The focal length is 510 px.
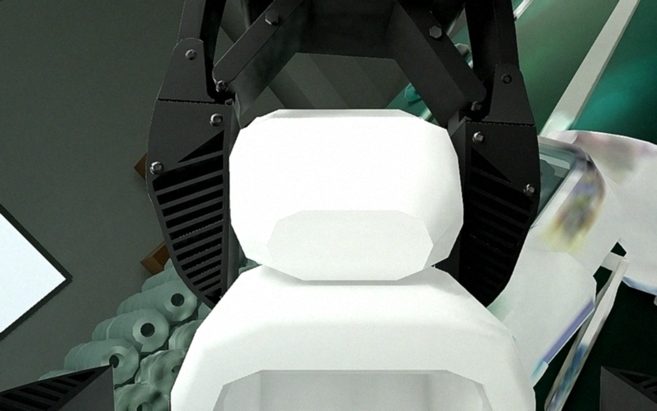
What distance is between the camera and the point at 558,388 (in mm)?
304

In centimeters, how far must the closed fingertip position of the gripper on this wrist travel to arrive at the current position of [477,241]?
5.4

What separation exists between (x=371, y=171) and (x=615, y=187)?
22.5cm

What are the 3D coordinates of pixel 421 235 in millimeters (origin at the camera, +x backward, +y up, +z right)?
(-101, -6, 18)

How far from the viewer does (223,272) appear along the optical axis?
141 mm

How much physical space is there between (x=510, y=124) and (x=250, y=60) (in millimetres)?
81

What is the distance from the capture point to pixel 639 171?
0.276m

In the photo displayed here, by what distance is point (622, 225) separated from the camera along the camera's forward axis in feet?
0.944

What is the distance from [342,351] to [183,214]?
75 millimetres

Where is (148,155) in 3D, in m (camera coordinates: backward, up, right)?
(-0.146, 0.014, -0.051)

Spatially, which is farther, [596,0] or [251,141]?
[596,0]

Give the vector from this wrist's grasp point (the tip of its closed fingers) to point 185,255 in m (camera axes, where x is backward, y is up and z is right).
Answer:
(-0.019, 0.029, -0.047)

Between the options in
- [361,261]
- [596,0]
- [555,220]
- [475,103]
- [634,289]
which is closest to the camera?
[361,261]

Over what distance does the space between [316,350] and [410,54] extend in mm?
120

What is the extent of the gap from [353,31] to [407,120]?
0.179ft

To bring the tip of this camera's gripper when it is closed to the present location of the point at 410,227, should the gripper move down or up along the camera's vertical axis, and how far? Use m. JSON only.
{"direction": "up", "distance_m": 0.038}

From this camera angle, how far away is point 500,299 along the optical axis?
26.3 centimetres

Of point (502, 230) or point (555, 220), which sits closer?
point (502, 230)

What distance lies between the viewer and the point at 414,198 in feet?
0.346

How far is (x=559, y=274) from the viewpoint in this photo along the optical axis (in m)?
0.260

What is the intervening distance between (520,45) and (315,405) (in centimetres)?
123.2

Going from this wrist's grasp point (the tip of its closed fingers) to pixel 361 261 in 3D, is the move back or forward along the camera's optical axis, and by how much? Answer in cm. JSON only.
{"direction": "back", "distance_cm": 2.6}

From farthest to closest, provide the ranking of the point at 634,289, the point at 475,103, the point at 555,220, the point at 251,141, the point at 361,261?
the point at 634,289, the point at 555,220, the point at 475,103, the point at 251,141, the point at 361,261

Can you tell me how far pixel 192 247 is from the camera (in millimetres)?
142

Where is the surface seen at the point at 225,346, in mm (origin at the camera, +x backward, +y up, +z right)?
(-86, -23, -17)

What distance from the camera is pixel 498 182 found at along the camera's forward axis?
153 millimetres

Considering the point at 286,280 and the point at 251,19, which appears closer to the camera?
the point at 286,280
